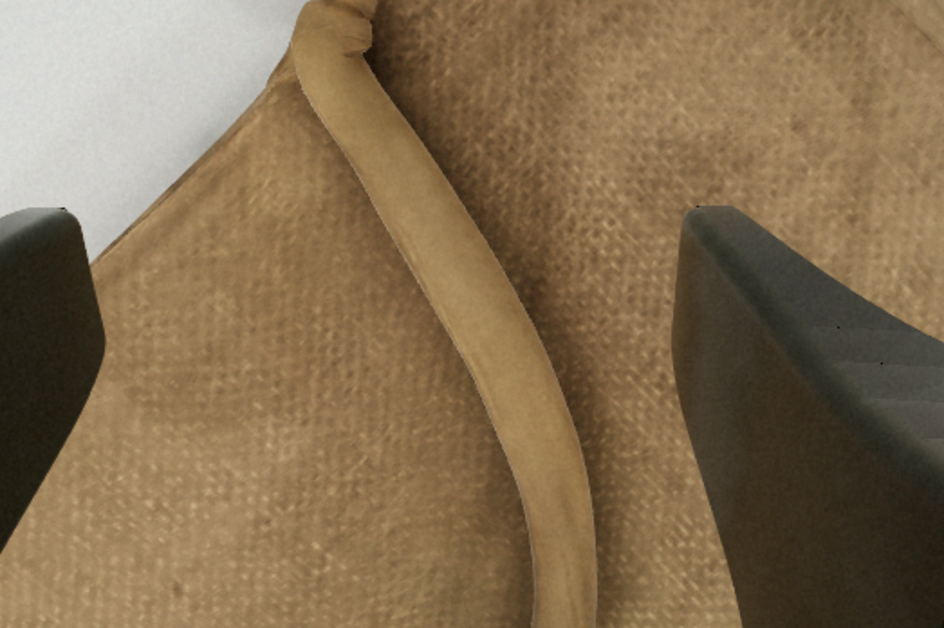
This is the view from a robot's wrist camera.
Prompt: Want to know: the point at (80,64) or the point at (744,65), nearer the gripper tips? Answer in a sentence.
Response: In the comparison of the point at (80,64) and the point at (744,65), the gripper's nearest is the point at (744,65).

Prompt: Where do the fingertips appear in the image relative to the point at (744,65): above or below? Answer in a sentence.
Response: The fingertips appear below the point at (744,65) in the image.

